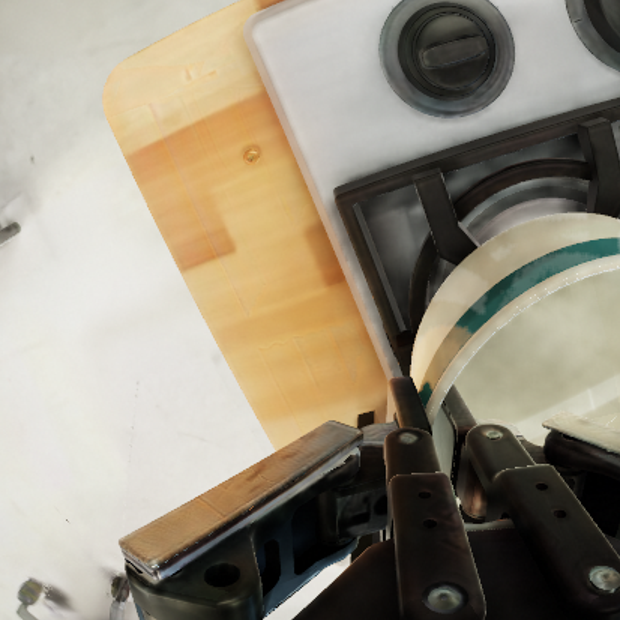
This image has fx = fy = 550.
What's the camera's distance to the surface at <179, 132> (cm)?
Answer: 22.3 cm
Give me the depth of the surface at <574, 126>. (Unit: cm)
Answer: 17.7 cm
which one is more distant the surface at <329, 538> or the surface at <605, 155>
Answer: the surface at <605, 155>
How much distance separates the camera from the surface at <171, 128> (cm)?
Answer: 22.3 cm
